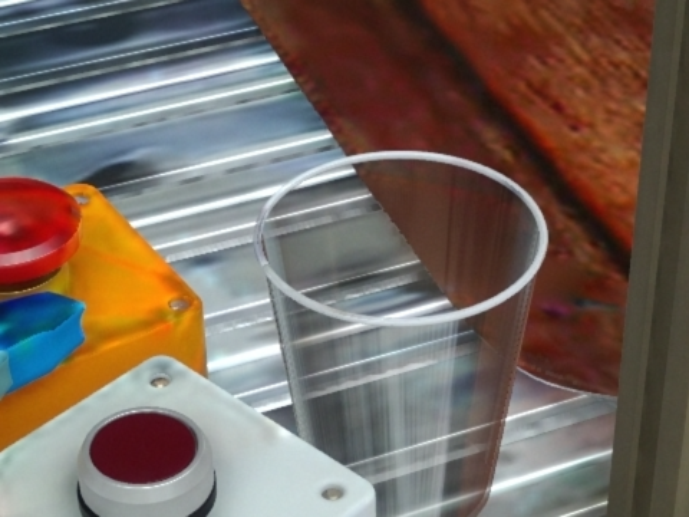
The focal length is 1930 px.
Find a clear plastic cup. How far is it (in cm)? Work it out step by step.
Pixel: (415, 325)
Edge pixels: (270, 302), (518, 360)
Size in pixels = sqrt((518 - 270)^2 + (360 - 302)^2) = 255 px
Actual size: about 6.4 cm
Distance from the camera = focal length * actual size / size in pixels = 1930 * 6.4 / 255 = 48.4 cm
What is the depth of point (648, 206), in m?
0.430
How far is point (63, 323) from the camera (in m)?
0.460
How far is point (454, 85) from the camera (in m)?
0.698
